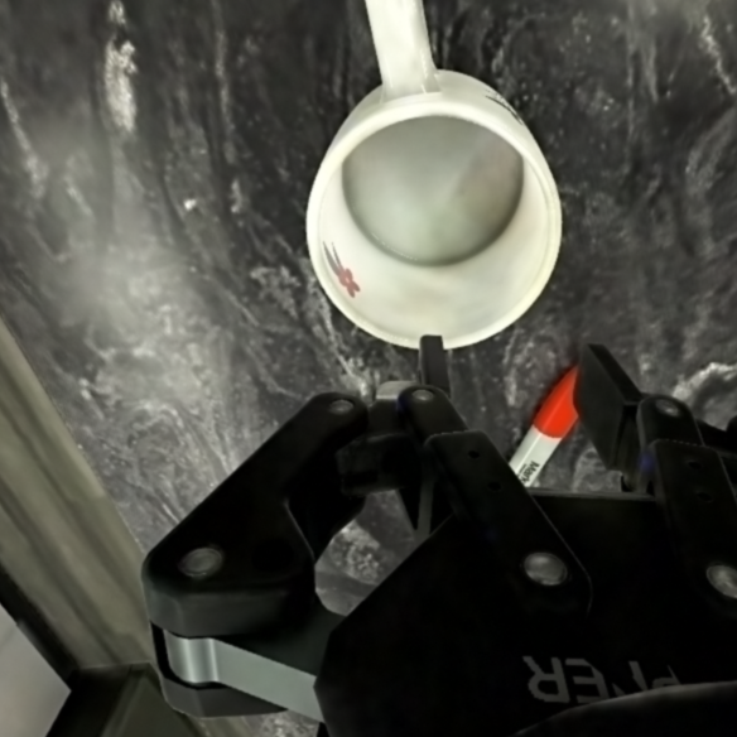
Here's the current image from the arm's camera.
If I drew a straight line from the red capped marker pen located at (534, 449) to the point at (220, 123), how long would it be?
Close to 25.7 cm.
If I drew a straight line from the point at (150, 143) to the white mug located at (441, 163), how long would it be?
Close to 14.8 cm.
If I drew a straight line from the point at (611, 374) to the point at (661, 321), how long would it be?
Close to 19.4 cm.
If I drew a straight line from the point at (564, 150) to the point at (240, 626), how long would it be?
Close to 25.9 cm.
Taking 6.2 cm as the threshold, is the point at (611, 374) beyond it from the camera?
Yes.
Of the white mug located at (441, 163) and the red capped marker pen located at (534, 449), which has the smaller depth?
The nearer one is the white mug.
